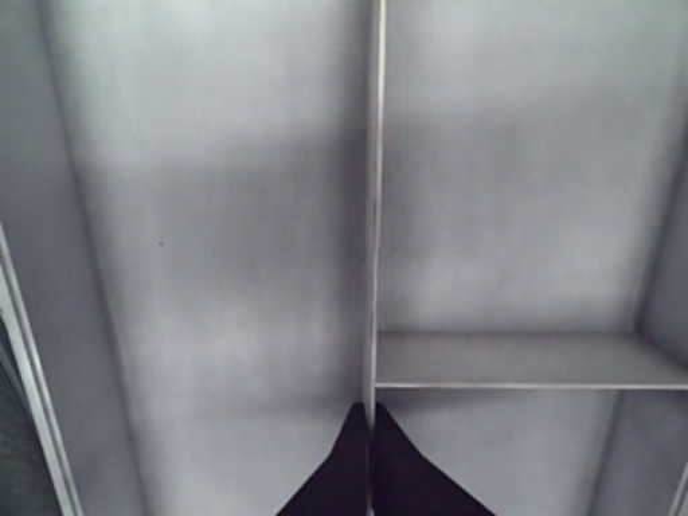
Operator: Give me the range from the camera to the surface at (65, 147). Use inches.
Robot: 4.0 inches.
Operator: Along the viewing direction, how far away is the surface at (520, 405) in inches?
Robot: 5.1 inches.
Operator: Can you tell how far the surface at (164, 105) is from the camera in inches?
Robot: 3.9 inches.
